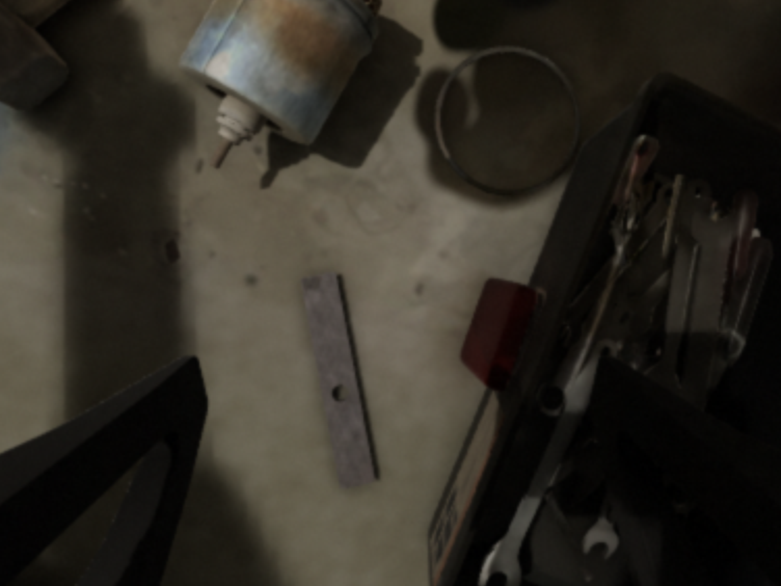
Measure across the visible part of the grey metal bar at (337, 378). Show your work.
Physical size ≈ 14.4 cm
Edges: (317, 274), (358, 485)
Apparent size = √((358 − 317)² + (485 − 274)²) = 215 px
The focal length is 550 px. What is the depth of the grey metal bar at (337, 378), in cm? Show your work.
Distance = focal length × physical size / apparent size = 550 × 14.4 / 215 = 36.8 cm
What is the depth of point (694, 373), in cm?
35.8
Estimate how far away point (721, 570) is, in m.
0.33
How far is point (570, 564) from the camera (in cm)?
38.7
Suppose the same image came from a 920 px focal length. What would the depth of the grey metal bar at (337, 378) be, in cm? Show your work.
Distance = focal length × physical size / apparent size = 920 × 14.4 / 215 = 61.6 cm
